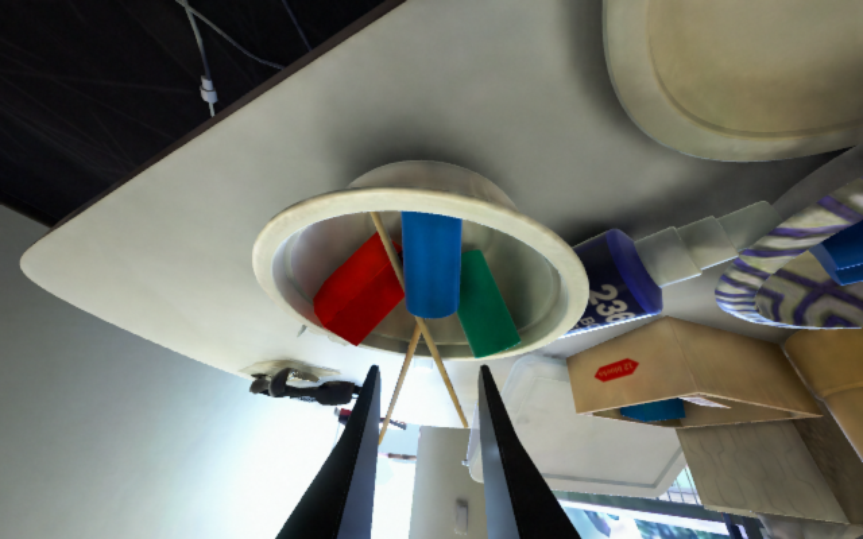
Can you confirm the jaws are lined up with the spray bottle @ (x=629, y=284) to within 4.9 cm?
a) No b) Yes
=> a
Can you confirm the jaws are lined up with the chopstick @ (x=422, y=328) to within 1.8 cm?
a) Yes b) No
=> b
Can you confirm the jaws are lined up with the green block @ (x=491, y=322) to within 2 cm?
a) Yes b) No
=> b
Can you confirm the jaws are lined up with the blue block @ (x=421, y=252) to within 1 cm?
a) Yes b) No
=> b
How far apart sideways are the gripper tips and the red block @ (x=375, y=280), and in what direction?
a) 3 cm right b) 3 cm left
=> b
gripper axis vs the spot at (x=321, y=206): inside 3 cm?
a) Yes b) No
=> b
